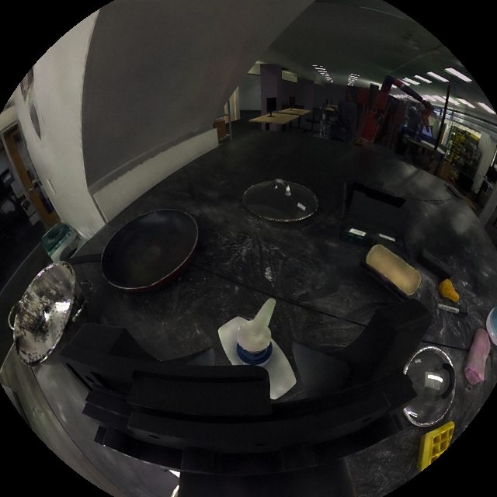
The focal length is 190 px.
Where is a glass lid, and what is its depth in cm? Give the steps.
Pixel: (267, 200)
Opposite edges: (243, 200), (318, 200)
Apparent span = 318 - 243 = 75 px
Actual span ≈ 23.5 cm
Depth = focal length · actual span / apparent span = 190 · 23.5 / 75 = 59.5 cm
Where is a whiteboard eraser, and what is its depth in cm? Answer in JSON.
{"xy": [443, 265], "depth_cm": 34.6}
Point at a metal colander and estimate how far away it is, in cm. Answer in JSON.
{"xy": [60, 310], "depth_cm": 31.1}
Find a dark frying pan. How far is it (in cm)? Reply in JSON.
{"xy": [168, 237], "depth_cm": 49.5}
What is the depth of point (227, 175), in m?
0.737
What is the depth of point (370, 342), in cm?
4.9
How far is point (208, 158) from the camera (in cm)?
89.7
